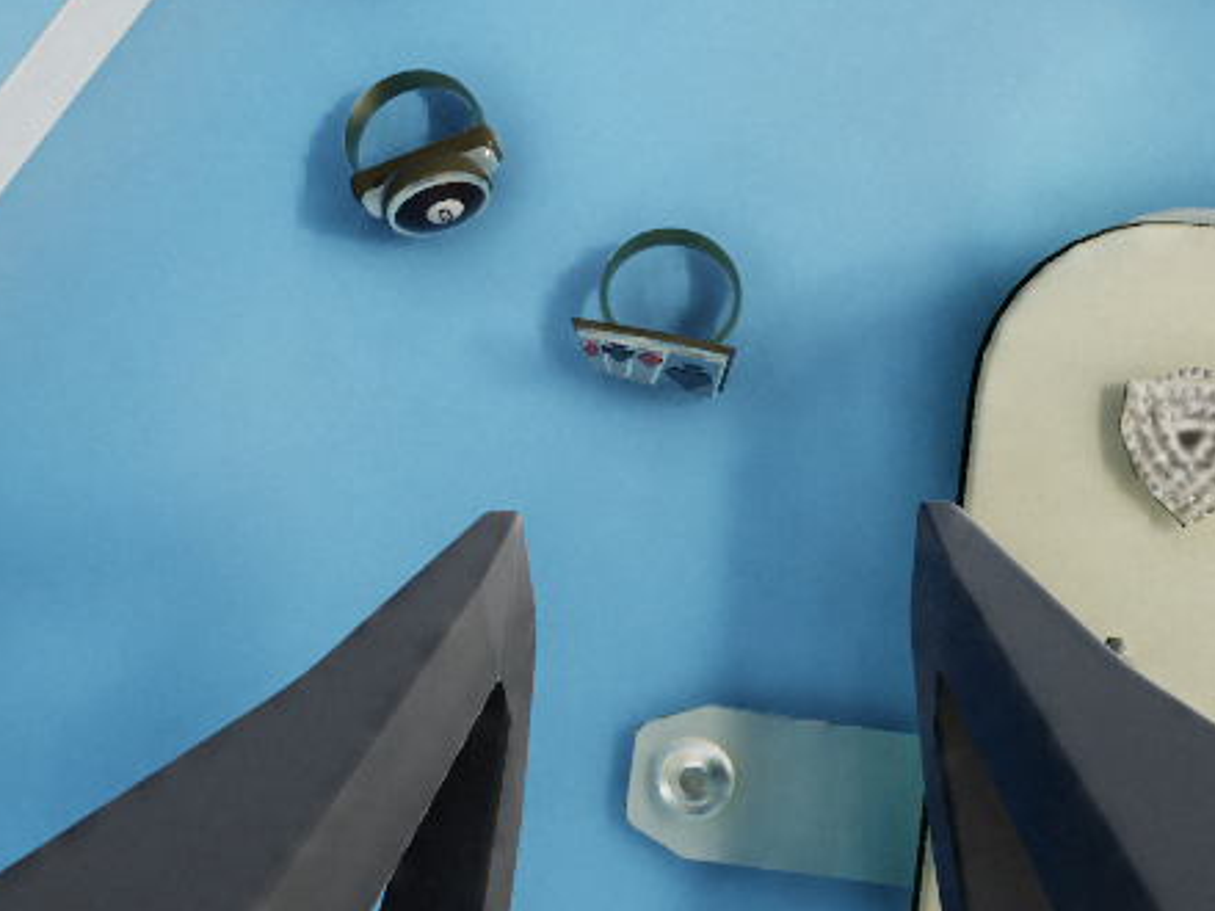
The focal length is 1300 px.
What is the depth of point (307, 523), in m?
0.184
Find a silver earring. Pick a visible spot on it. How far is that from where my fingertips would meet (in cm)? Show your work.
Where the fingertips would meet: pixel (721, 560), depth ≈ 11.4 cm
Silver earring: pixel (1197, 429), depth ≈ 15.3 cm
Forward = object depth - fingertip depth = 15.3 - 11.4 = 3.9 cm
Right of the fingertips ≈ 5.7 cm
Down from the fingertips ≈ -1.2 cm
Total distance = √(forward² + right² + down²) = √(3.9² + 5.7² + (-1.2)²) = 7.0 cm
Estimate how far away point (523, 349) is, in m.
0.183
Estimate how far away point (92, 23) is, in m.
0.175
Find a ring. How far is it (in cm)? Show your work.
Pixel: (686, 357)
Edge pixels: (642, 383), (680, 229)
Span in pixels = √((680 - 642)² + (383 - 229)²) = 159 px
Actual span ≈ 2.2 cm
Depth = focal length × actual span / span in pixels = 1300 × 2.2 / 159 = 18.0 cm
